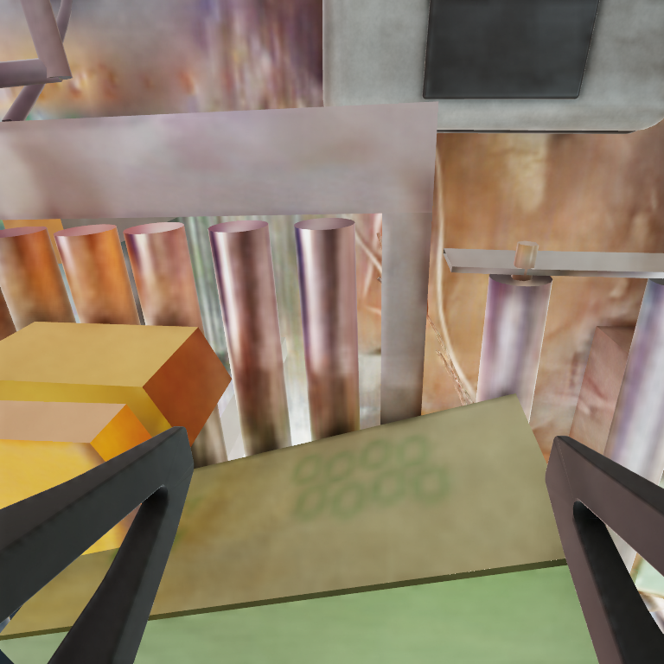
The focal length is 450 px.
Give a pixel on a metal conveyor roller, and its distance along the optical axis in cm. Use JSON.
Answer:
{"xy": [262, 397], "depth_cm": 23.5}

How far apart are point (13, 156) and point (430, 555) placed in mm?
229

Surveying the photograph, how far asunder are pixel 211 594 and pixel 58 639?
0.072 meters

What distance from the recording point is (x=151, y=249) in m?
0.208

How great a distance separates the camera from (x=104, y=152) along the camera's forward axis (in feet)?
0.612

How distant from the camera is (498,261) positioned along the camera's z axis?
20.7 centimetres

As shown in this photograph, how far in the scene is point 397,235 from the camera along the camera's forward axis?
18.7 centimetres

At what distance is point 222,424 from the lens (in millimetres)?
723

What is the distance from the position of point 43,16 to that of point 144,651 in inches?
11.87

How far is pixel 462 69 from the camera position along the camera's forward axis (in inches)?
22.72

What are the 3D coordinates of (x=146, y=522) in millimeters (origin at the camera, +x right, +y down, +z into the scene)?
(-41, 42, 100)

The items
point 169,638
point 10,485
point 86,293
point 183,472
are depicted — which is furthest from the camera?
point 86,293

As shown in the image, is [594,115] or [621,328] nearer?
[594,115]

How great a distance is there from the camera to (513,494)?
15.9cm

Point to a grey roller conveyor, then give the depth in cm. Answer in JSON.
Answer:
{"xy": [533, 259], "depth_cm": 19.7}

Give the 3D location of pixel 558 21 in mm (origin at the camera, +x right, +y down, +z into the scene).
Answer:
(275, -377, 545)

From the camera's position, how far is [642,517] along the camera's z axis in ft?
0.239
